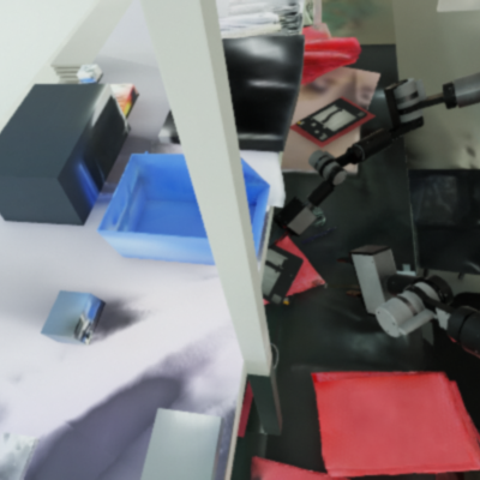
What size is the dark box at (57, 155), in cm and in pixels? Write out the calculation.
Real size ≈ 39.1 cm
Edges: (11, 221), (109, 84)
Size in pixels = √((109 - 11)² + (221 - 84)²) = 168 px
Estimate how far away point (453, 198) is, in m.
1.66
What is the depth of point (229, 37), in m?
1.37
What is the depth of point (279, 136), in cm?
103.6
